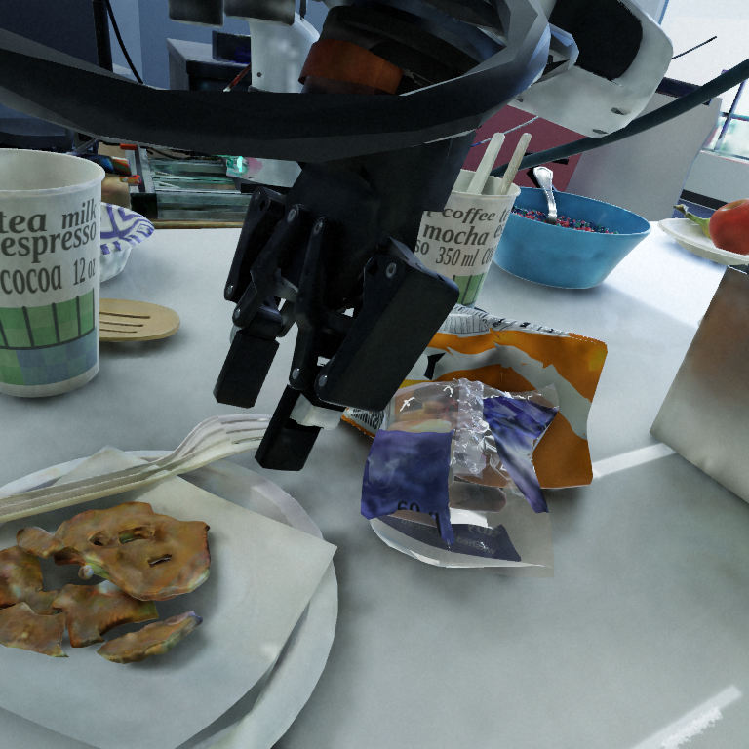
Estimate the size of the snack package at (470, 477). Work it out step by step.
Actual size ~ 7.5 cm
Opposite edges: (363, 474), (537, 479)
Size in the image = sqrt((537 - 363)**2 + (479 - 474)**2) = 174 px
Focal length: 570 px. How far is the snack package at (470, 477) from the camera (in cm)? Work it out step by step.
Depth = focal length * actual size / size in the image = 570 * 7.5 / 174 = 24.6 cm
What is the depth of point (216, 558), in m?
0.220
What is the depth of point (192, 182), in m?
0.938
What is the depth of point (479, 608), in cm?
22.8
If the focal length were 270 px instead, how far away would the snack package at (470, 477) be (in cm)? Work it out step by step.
Depth = focal length * actual size / size in the image = 270 * 7.5 / 174 = 11.6 cm
